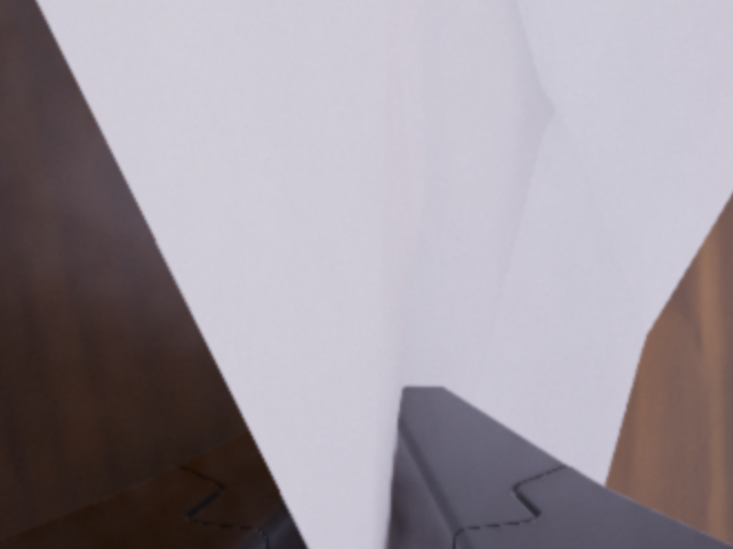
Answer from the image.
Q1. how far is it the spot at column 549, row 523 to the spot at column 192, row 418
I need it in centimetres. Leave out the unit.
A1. 12

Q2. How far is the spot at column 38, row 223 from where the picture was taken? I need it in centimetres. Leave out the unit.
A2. 21

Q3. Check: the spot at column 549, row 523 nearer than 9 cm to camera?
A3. nope

